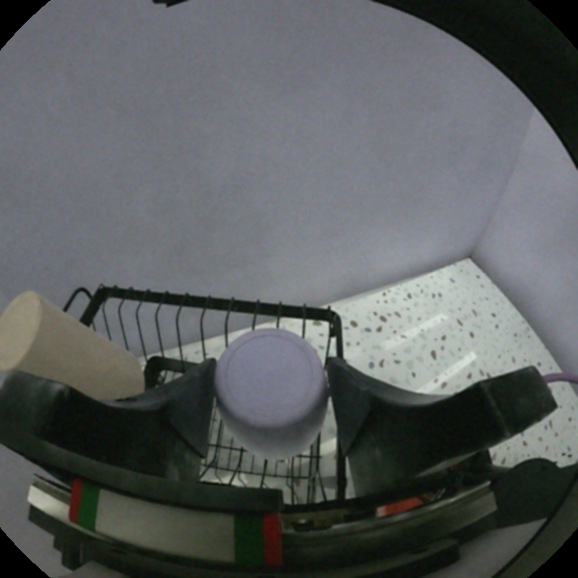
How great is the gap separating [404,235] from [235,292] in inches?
14.59

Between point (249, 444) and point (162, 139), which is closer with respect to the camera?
point (249, 444)

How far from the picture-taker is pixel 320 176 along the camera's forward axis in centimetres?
34.3

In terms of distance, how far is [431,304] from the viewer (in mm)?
568

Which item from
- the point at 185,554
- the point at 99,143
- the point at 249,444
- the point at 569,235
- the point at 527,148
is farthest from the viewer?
the point at 527,148

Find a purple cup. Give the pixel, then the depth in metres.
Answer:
(260, 407), 0.106 metres

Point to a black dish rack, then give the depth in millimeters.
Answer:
[204, 302], 243 millimeters

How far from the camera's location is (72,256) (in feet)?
0.881

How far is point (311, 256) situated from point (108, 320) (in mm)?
380

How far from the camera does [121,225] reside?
10.94 inches

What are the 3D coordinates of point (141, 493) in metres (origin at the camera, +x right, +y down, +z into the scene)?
(-0.018, 0.025, 0.021)

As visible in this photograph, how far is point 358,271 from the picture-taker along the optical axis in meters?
0.543

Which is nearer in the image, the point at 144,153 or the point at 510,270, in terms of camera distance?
the point at 144,153

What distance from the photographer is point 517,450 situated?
1.010ft

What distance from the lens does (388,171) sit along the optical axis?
376mm

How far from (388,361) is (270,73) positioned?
506mm

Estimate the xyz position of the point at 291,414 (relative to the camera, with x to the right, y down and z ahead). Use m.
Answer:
(0.001, 0.055, 0.104)

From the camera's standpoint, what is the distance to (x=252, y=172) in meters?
0.304

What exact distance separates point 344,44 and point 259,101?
133mm
